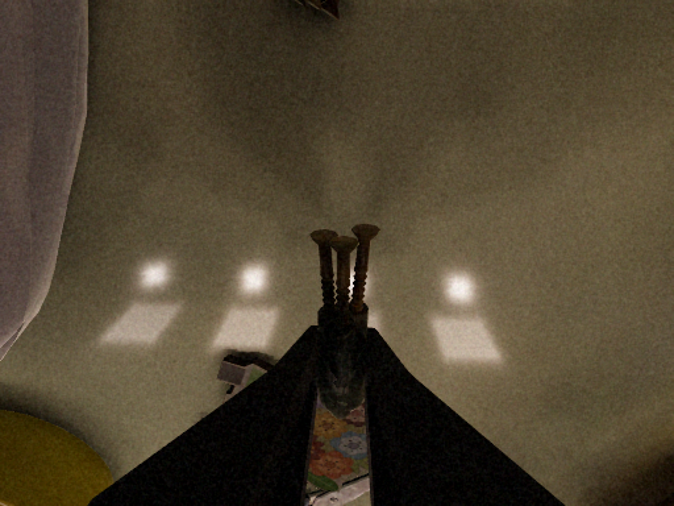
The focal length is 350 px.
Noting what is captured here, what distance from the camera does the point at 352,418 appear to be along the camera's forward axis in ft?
0.63

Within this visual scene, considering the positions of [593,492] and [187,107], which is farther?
[593,492]

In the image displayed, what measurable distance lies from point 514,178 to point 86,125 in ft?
0.55

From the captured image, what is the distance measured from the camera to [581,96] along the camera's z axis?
0.12m

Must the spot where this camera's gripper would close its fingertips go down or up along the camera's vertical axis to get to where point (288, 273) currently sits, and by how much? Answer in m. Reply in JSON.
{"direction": "up", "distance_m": 0.020}

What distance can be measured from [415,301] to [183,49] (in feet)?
0.45

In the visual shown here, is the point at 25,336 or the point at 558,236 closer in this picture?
the point at 558,236

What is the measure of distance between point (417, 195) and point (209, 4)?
0.10 meters

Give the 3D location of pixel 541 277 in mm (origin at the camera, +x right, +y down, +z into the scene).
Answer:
(92, 11, 155)

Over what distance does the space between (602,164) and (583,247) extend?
0.04 meters

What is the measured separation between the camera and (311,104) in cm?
12.8

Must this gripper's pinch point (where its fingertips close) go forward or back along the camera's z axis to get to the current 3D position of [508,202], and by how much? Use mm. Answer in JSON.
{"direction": "forward", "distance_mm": 25}

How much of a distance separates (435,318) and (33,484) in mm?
240

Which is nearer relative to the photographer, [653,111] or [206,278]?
[653,111]

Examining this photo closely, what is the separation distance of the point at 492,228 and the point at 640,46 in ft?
0.24

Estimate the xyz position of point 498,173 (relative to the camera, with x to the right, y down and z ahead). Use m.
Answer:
(0.063, -0.031, 0.135)

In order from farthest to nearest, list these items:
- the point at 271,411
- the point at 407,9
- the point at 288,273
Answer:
the point at 288,273 > the point at 407,9 > the point at 271,411

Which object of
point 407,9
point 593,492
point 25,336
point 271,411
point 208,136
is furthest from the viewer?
point 593,492

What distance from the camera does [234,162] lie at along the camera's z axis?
13.9 cm

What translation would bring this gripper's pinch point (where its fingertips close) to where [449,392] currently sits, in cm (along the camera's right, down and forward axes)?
(6.0, 4.7, 7.5)

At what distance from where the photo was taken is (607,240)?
0.15 meters

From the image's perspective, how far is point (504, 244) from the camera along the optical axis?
14.9cm

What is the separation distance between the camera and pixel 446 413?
62 mm

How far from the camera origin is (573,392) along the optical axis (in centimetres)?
18.5

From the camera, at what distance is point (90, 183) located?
14.6 centimetres

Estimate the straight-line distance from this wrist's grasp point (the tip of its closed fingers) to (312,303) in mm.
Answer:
54

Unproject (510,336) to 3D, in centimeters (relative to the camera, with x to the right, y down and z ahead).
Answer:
(8.5, 4.1, 17.1)
